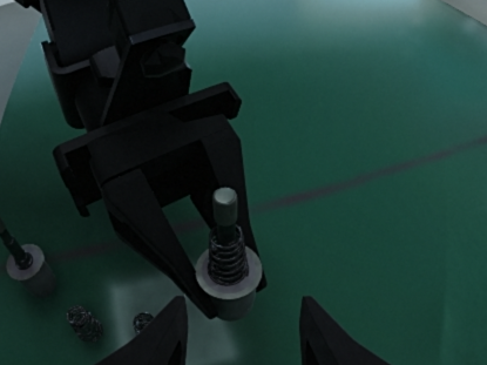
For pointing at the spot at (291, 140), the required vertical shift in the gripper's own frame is down.
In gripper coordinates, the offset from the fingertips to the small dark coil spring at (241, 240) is 0.1cm left, 0.6cm up and 3.4cm forward.
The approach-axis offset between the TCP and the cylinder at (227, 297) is 3.2cm.
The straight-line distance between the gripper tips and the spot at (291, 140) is 27.0cm.
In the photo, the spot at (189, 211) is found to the left of the gripper.
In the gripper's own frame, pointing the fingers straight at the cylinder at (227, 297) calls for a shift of 0.7cm left and 2.4cm down.
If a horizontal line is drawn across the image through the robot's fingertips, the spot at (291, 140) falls above it.
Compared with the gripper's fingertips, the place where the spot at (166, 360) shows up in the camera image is lower.
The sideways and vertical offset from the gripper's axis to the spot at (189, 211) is 4.5cm left and 6.4cm down.
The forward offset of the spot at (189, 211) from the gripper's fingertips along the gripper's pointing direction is 17.7cm.
